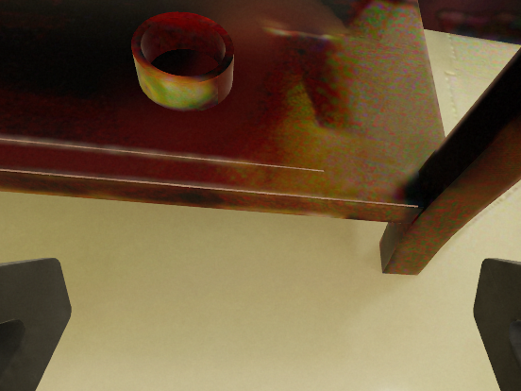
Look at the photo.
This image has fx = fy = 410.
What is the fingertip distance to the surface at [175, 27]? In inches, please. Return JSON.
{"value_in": 15.1}
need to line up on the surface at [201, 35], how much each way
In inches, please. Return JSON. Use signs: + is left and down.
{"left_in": 3.5, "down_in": -2.6}
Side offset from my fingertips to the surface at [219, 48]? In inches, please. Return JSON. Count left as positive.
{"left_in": 2.8}
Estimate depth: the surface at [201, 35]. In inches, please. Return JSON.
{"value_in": 15.8}
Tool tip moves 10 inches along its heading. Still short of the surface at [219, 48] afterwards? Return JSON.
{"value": true}
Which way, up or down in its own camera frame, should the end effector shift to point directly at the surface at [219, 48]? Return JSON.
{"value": "up"}
